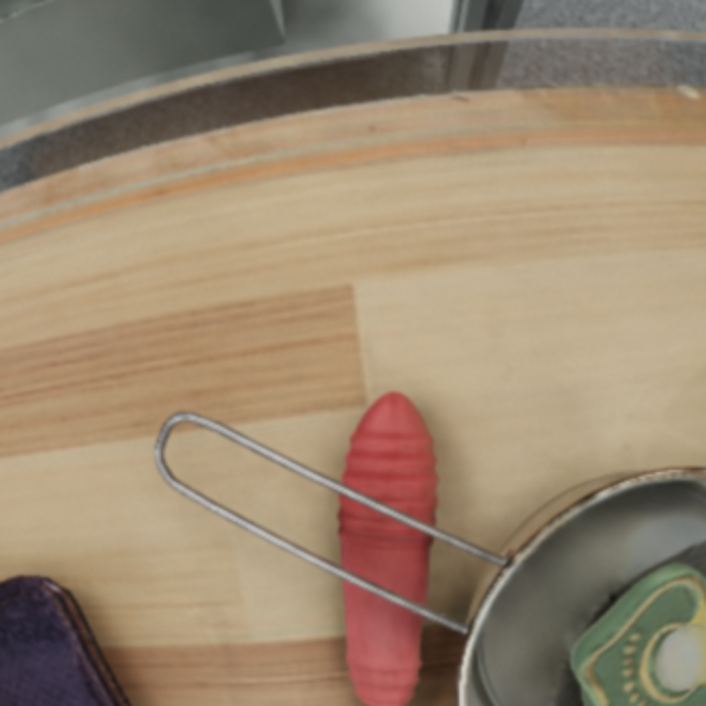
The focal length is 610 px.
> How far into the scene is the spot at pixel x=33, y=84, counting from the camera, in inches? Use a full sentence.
The depth of the spot at pixel x=33, y=84 is 17.8 inches.
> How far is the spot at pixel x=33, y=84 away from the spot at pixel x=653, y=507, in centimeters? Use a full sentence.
The direct distance between the spot at pixel x=33, y=84 and the spot at pixel x=653, y=507 works out to 54.7 centimeters.
